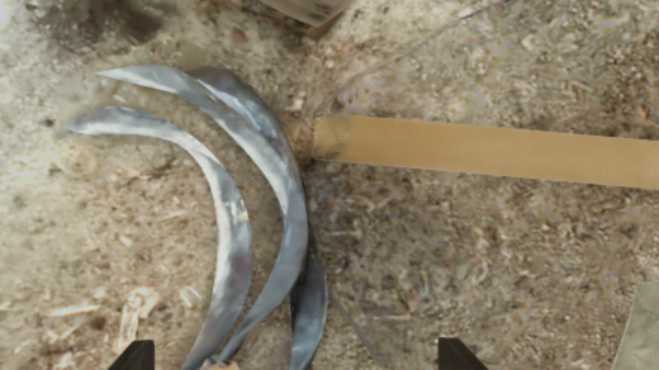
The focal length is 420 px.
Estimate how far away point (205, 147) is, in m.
0.36
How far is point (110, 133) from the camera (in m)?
0.35
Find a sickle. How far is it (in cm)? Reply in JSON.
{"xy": [226, 190], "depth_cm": 36.5}
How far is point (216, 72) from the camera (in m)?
0.36
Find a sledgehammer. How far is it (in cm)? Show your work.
Location: (548, 157)
Endpoints: (504, 175), (508, 127)
Size in the image = sqrt((508 - 504)^2 + (175 - 127)^2) = 48 px
Actual size: about 3.9 cm
Depth = focal length * actual size / size in the image = 420 * 3.9 / 48 = 34.1 cm
